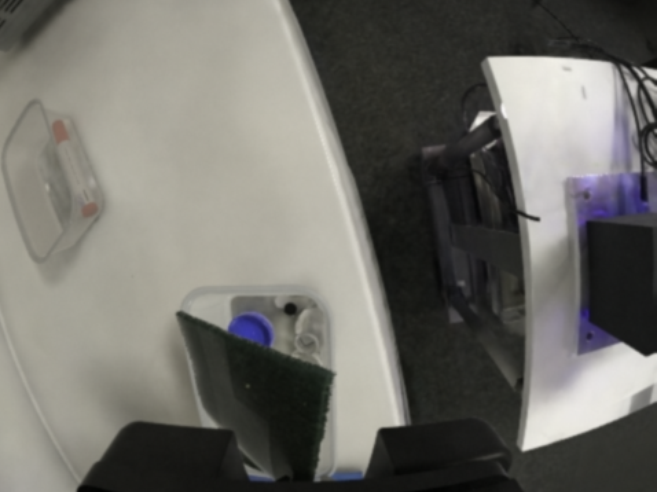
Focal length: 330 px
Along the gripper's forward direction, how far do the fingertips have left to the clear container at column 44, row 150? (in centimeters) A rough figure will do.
23 cm more.
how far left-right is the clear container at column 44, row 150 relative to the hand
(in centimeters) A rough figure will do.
Something like 32 cm left.
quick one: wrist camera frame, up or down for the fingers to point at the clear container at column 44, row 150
Go up to aim at the clear container at column 44, row 150.
